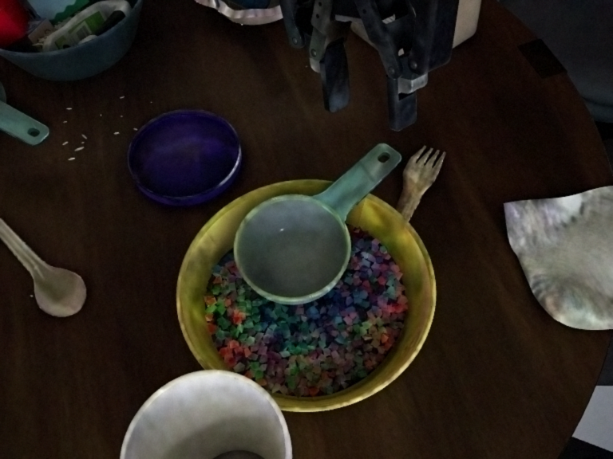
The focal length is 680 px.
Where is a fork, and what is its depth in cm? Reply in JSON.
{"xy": [417, 179], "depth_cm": 57.4}
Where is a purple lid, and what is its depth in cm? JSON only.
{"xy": [209, 146], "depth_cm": 61.8}
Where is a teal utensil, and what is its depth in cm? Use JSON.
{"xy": [274, 234], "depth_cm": 51.3}
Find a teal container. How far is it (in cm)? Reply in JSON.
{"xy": [14, 125], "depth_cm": 57.9}
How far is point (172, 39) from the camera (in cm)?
70.1
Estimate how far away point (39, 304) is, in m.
0.536
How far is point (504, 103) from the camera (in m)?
0.629
